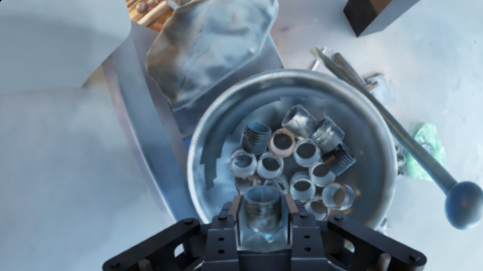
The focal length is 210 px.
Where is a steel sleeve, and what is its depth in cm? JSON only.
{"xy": [268, 216], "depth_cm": 14.2}
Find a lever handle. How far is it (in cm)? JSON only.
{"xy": [462, 206], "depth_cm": 10.6}
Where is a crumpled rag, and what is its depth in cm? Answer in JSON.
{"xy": [247, 9], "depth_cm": 14.4}
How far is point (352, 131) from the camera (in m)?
0.20
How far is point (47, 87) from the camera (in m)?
0.09
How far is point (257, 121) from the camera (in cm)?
23.0
